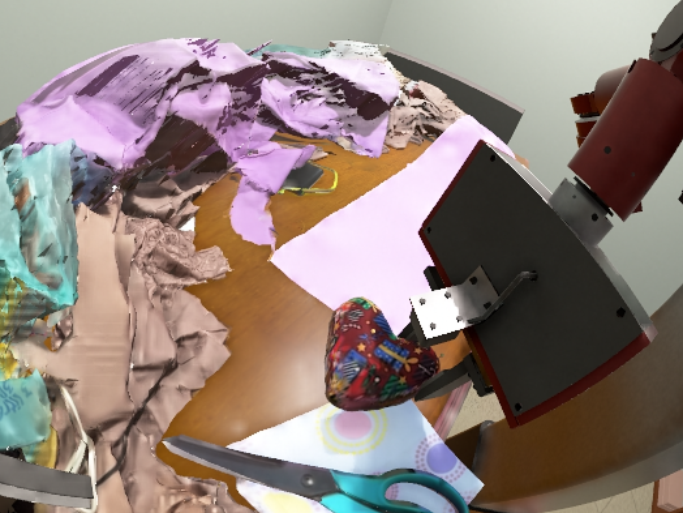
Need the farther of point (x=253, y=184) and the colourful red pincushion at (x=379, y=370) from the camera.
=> It's point (x=253, y=184).
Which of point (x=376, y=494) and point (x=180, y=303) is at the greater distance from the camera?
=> Point (x=180, y=303) is farther.
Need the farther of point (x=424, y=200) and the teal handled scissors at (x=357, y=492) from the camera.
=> The more distant is point (x=424, y=200).
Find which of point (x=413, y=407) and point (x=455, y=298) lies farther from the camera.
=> Point (x=413, y=407).
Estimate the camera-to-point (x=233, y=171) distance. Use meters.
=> I'd say 0.417 m.
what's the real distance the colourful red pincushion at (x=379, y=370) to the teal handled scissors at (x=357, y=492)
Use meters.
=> About 0.089 m apart.
